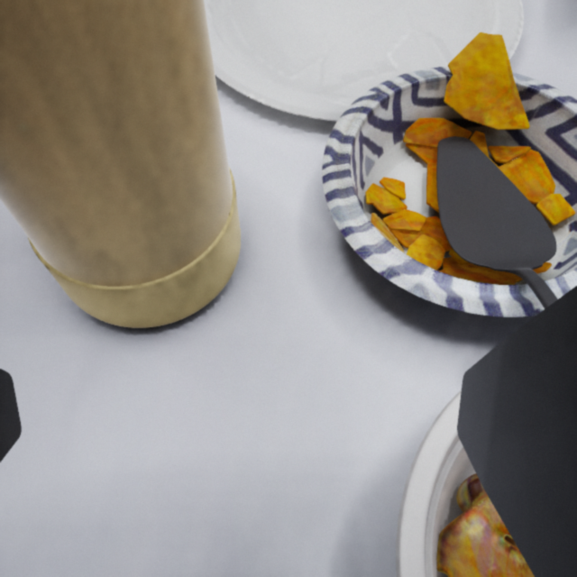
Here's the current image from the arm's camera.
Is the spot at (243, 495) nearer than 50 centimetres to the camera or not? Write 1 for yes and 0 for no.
1
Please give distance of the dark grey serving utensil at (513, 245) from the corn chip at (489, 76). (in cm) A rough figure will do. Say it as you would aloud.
Ten centimetres
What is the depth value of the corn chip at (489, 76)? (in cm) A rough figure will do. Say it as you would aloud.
Twenty-nine centimetres
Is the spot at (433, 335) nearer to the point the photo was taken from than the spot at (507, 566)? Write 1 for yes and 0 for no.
0
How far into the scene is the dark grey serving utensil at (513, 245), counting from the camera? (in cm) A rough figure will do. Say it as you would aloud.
Twenty-five centimetres
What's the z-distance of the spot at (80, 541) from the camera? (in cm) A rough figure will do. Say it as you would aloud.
Twenty-two centimetres
